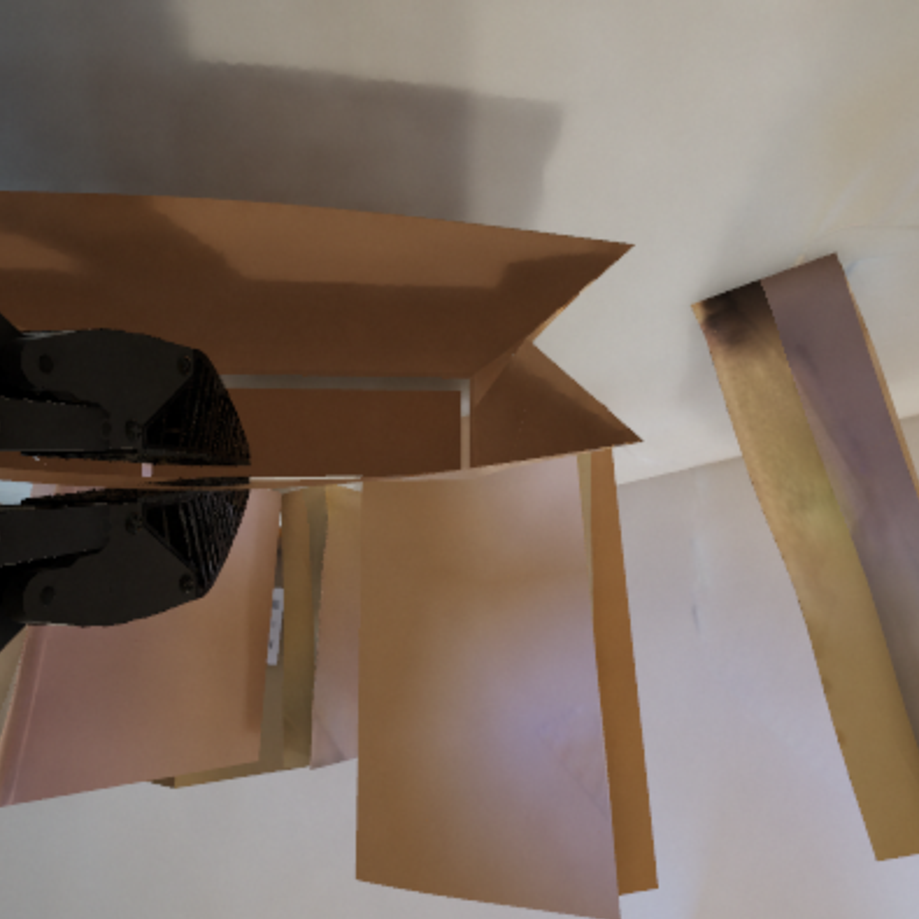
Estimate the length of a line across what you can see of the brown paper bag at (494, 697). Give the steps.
Real size ≈ 21.5 cm
Edge pixels: (358, 711), (636, 683)
Size in the image = √((636 − 358)² + (711 − 683)²) = 279 px
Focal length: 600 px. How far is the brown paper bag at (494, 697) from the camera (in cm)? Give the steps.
Distance = focal length × real size / size in the image = 600 × 21.5 / 279 = 46.2 cm
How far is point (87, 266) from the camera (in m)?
0.181
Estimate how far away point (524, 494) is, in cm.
43.2
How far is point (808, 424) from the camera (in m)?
0.308
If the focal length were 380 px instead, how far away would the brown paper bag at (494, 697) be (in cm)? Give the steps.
Distance = focal length × real size / size in the image = 380 × 21.5 / 279 = 29.3 cm
